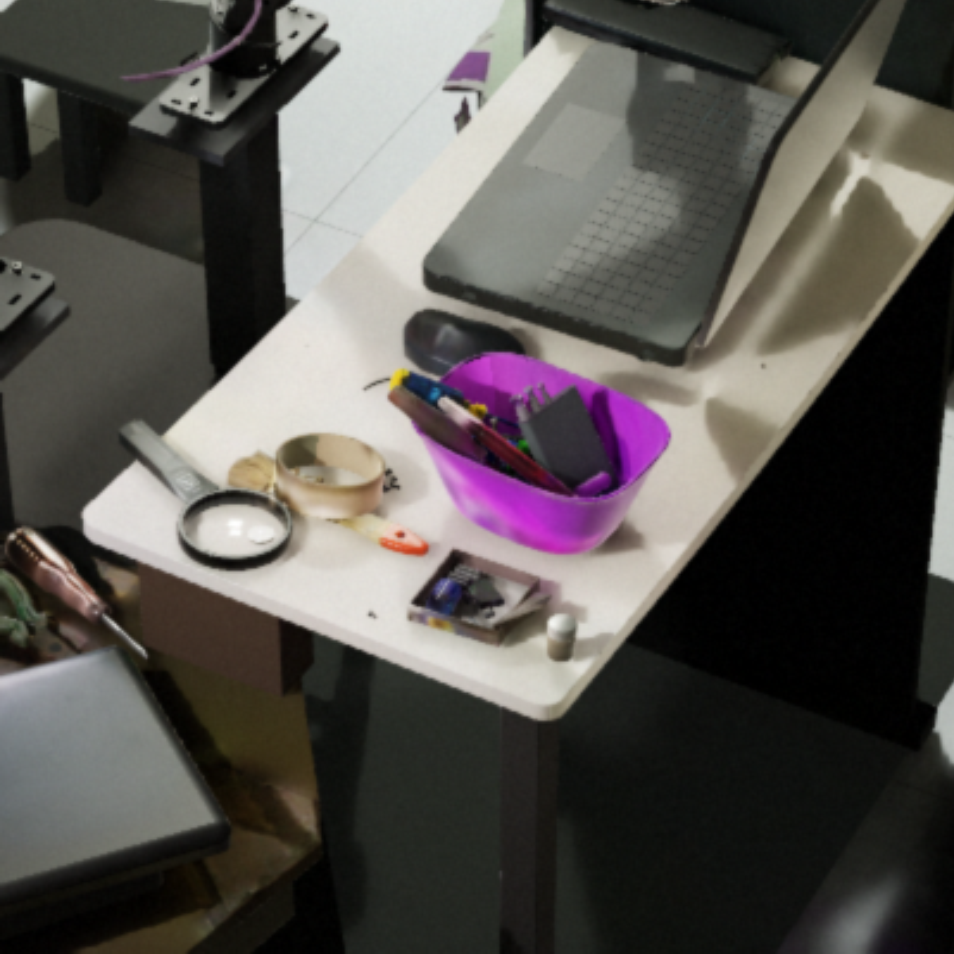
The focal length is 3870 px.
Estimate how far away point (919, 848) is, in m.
4.003
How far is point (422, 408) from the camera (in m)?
3.135
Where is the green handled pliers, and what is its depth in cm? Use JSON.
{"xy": [48, 645], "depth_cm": 320.6}
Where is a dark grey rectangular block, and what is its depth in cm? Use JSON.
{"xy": [567, 450], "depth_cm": 317.2}
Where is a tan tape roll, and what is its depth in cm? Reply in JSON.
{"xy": [365, 462], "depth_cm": 322.0}
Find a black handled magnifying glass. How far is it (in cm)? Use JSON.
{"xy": [248, 526], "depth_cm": 314.7}
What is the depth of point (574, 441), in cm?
317.7
